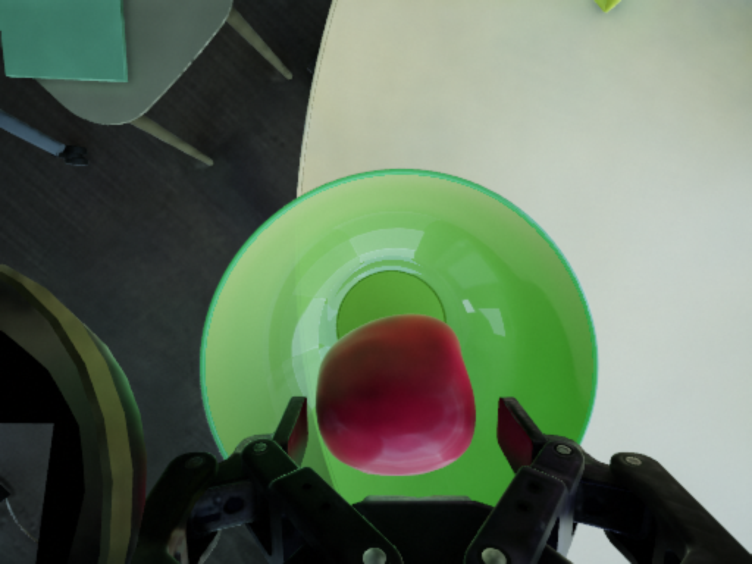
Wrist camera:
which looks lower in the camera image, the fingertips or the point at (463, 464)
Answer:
The point at (463, 464).
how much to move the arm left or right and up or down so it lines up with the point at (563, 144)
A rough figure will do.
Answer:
Right: 4 inches and up: 5 inches.
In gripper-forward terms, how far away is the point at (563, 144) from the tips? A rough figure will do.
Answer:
2 inches.
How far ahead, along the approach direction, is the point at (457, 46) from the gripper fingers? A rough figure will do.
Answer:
2 inches.
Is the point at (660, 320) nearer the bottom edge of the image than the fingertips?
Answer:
No.
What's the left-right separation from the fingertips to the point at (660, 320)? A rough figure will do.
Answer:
Right: 6 inches.
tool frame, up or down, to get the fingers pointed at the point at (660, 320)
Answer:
Up.
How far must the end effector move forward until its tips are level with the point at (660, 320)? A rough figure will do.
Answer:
2 inches.
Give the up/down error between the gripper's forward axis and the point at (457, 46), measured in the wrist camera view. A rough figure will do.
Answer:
Up: 7 inches.
